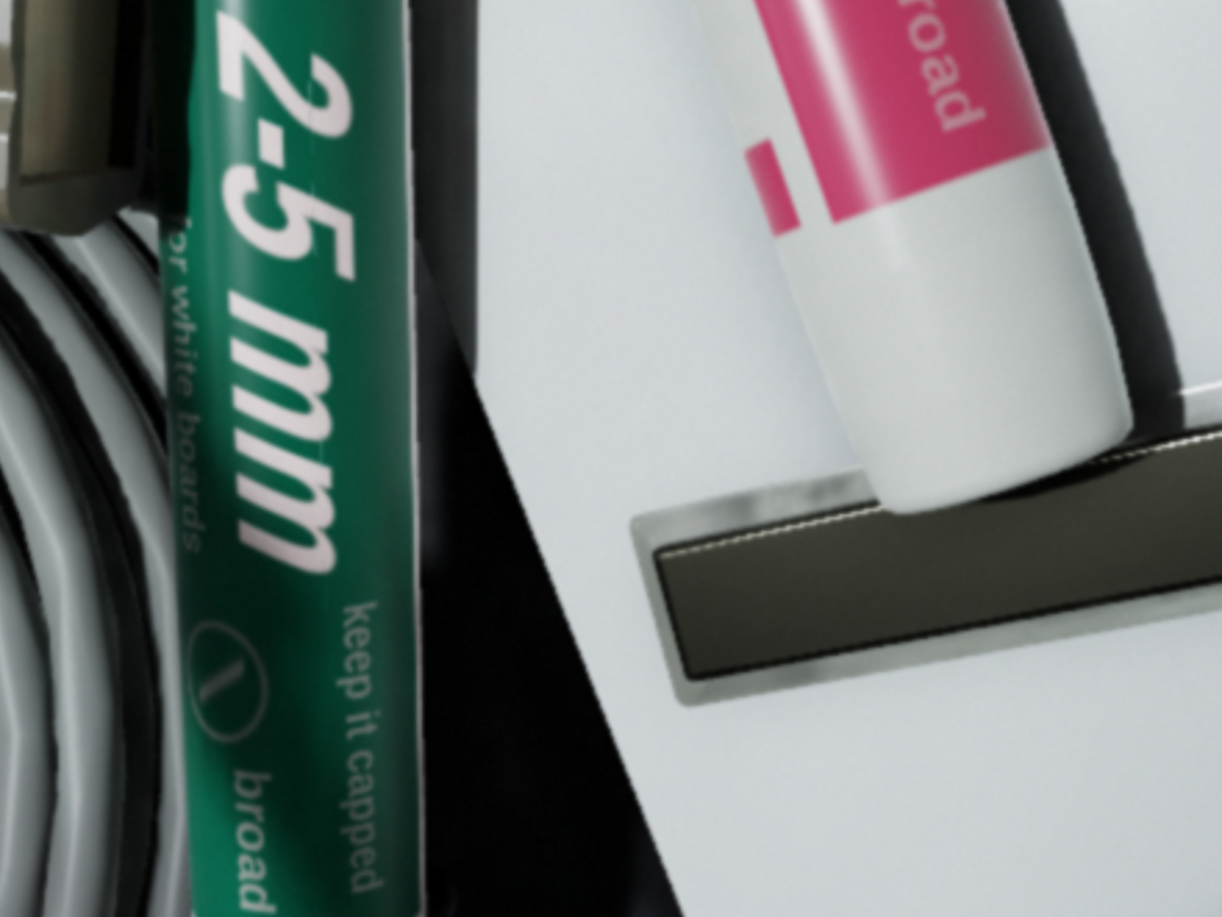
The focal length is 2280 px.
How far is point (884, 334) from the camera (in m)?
0.129
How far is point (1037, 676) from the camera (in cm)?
14.7
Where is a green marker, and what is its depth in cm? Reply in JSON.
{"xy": [293, 501], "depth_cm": 15.0}
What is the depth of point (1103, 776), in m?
0.147
